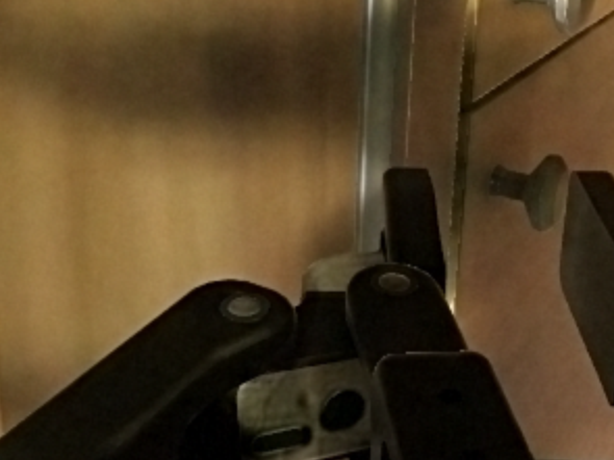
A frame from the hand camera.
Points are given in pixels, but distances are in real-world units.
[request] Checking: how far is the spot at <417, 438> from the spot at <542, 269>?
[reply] 16.3 inches
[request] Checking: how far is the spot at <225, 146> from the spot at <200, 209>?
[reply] 0.6 inches
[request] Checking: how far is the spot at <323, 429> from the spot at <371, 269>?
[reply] 0.8 inches
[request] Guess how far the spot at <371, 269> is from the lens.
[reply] 5.1 inches
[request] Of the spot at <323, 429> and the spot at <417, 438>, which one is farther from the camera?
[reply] the spot at <323, 429>
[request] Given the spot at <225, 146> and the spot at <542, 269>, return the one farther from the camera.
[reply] the spot at <542, 269>
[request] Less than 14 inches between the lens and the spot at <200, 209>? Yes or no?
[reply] yes
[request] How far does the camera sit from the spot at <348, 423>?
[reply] 5.0 inches
